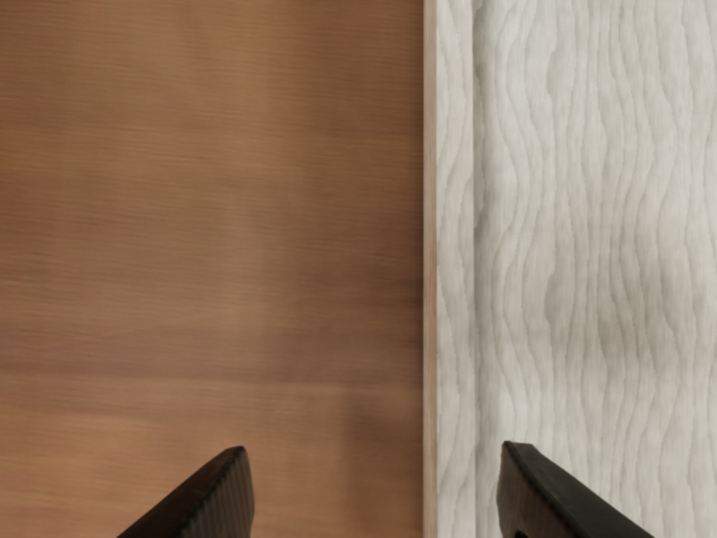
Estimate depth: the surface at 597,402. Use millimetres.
Close to 145 millimetres.
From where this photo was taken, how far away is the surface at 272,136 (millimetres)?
160 millimetres, roughly.
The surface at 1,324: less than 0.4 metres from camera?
yes
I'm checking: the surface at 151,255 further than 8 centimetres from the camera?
yes
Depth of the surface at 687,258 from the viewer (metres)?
Estimated at 0.147 metres.
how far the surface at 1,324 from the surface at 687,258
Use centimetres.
19.6 centimetres or so.
